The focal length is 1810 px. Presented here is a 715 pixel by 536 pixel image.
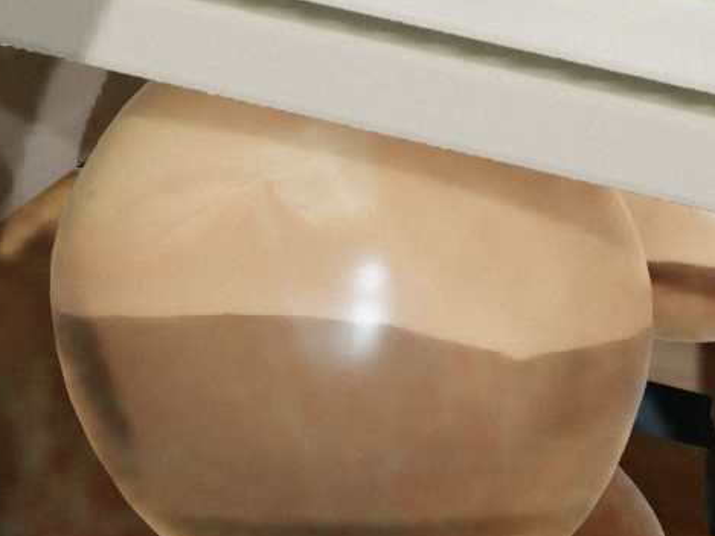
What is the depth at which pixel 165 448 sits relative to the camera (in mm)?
169

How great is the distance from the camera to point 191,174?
16.4 cm

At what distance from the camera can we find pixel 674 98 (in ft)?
0.45

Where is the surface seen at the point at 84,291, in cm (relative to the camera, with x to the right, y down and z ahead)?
(-2.6, 0.2, 17.1)

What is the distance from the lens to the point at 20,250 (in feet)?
0.74

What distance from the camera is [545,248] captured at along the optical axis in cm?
16.8

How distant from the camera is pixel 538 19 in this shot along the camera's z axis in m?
0.14

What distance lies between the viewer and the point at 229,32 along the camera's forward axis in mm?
139

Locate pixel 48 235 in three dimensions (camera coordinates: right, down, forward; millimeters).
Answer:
(-39, -4, 228)

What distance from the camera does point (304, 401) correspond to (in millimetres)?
161

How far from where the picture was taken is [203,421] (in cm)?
16.4

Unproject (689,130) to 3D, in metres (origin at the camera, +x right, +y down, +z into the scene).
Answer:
(0.024, -0.010, 0.134)
